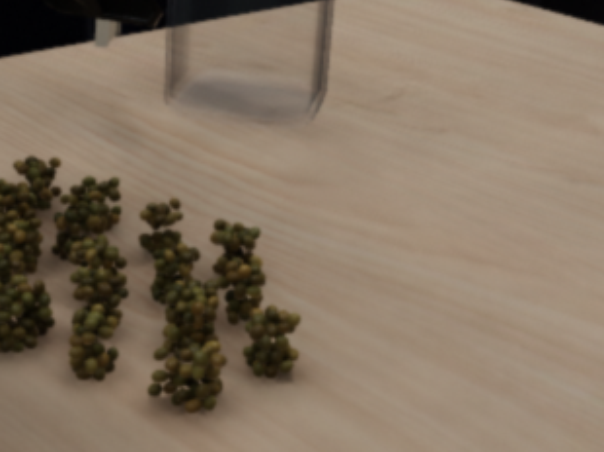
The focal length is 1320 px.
### How far into the scene is point x=511, y=256, counting from the camera? In mm, please. Just the number.
497

### From where the camera stands, is point x=357, y=388 or point x=532, y=149 closer?
point x=357, y=388

### In terms of distance from the camera, by what margin does point x=230, y=162 exceed point x=439, y=281? In mm, please. Just the number.
93

### What's the depth to point x=158, y=158? In mm, please. Just the number.
563

